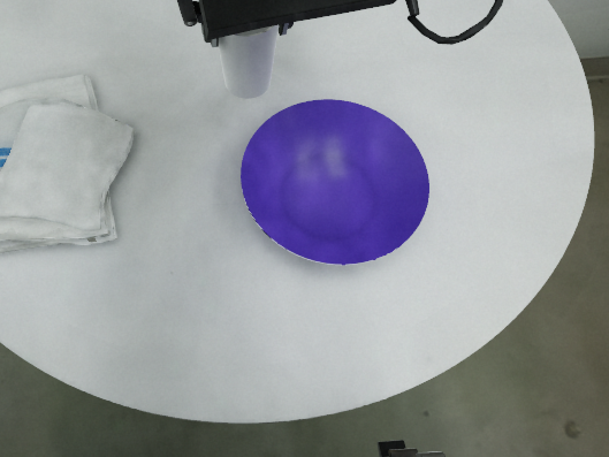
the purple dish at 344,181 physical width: 0.202m
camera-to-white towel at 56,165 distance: 0.571m
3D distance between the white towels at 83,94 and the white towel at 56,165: 0.112m
